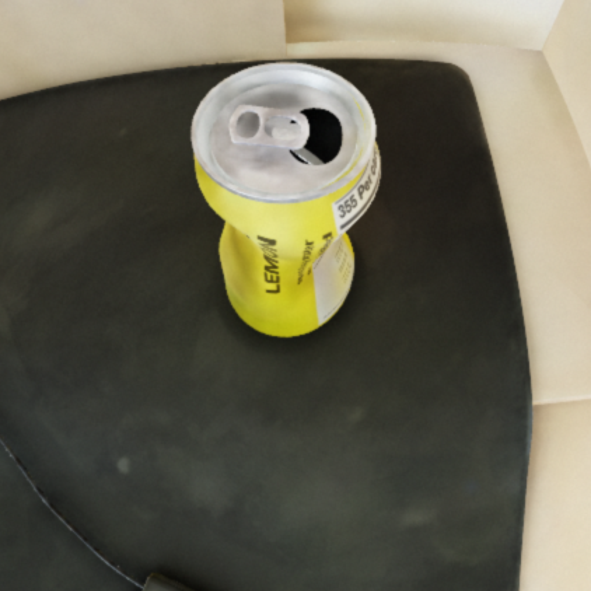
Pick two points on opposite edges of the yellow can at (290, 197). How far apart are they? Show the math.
Actual span: about 5.1 cm
Edges: (213, 209), (378, 185)
Apparent span = sqrt((378 - 213)^2 + (209 - 185)^2) = 167 px
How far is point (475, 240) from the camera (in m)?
0.251
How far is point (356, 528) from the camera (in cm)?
23.3
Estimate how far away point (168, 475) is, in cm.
24.4
